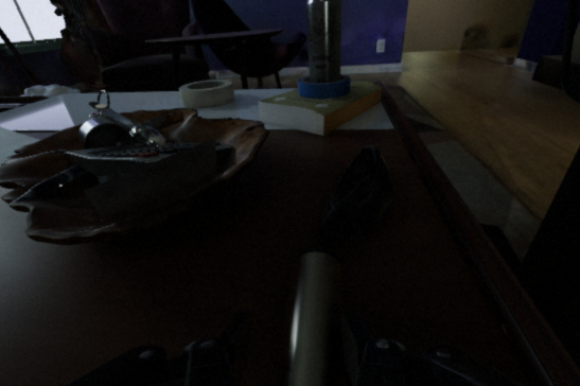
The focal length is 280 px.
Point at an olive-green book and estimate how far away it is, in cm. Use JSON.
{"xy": [271, 107], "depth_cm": 46.6}
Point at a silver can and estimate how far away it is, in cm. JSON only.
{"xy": [322, 47], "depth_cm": 45.7}
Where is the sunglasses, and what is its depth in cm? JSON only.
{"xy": [341, 215], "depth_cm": 21.7}
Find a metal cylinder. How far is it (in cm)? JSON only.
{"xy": [308, 331], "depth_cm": 13.1}
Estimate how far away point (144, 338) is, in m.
0.165
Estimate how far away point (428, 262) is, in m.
0.203
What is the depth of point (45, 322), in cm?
17.7
